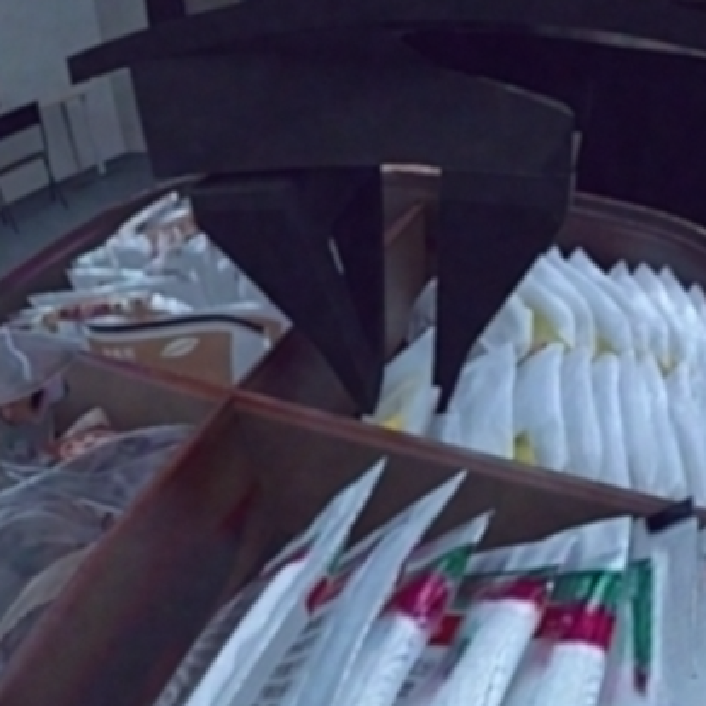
Operator: What's the depth of the spot at pixel (x=548, y=357) in this frame?
(A) 13 centimetres (B) 22 centimetres
Robot: (A) 13 centimetres
Operator: What depth does the camera see the spot at pixel (x=115, y=657) at?
(A) 13 centimetres (B) 8 centimetres
Robot: (B) 8 centimetres
Operator: How do the spot at pixel (x=512, y=358) and the spot at pixel (x=693, y=212) compare, which is closer to the camera?
(A) the spot at pixel (x=693, y=212) (B) the spot at pixel (x=512, y=358)
Robot: (B) the spot at pixel (x=512, y=358)
Operator: How far away from the viewer does the spot at pixel (x=65, y=311) sit?
(A) 22 centimetres (B) 10 centimetres (C) 15 centimetres
Robot: (C) 15 centimetres
Operator: Looking at this photo, what's the depth of the spot at pixel (x=679, y=329)?
(A) 4 centimetres (B) 13 centimetres (C) 25 centimetres (D) 7 centimetres
Robot: (B) 13 centimetres
Operator: distance camera the spot at pixel (x=382, y=391)
(A) 29 centimetres (B) 14 centimetres
Robot: (B) 14 centimetres
